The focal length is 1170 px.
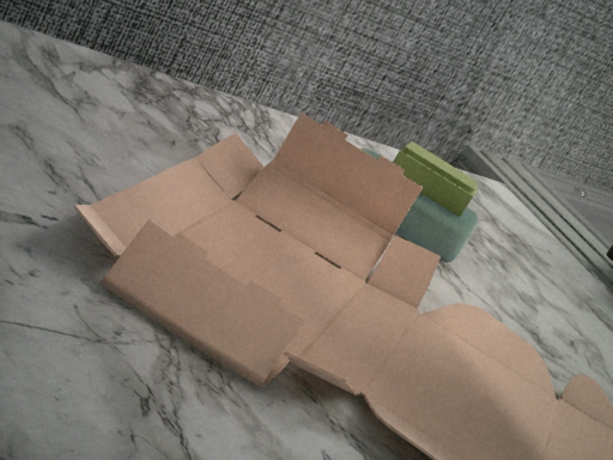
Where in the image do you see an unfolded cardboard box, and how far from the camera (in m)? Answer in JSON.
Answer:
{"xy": [474, 391], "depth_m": 0.669}

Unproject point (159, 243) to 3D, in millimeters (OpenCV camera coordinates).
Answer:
(-74, 7, 587)

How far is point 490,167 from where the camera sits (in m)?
1.14

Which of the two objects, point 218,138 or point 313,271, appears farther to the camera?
point 218,138

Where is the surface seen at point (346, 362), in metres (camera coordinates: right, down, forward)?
(0.022, 0.071, 0.627)

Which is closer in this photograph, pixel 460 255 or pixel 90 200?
pixel 90 200

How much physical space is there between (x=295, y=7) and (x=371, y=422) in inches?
20.09

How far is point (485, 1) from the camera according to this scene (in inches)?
42.67

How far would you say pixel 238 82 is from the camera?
3.391 feet

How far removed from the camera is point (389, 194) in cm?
76.7

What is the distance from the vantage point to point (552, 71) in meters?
1.16

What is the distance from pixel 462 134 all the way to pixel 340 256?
451 millimetres

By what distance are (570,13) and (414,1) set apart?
0.17 meters

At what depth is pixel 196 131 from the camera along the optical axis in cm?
83.7

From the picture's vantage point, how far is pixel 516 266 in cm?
91.9

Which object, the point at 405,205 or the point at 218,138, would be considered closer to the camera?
the point at 405,205

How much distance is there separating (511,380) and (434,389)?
82 mm

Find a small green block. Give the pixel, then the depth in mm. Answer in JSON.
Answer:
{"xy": [425, 170], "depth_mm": 849}

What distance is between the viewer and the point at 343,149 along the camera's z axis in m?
0.77
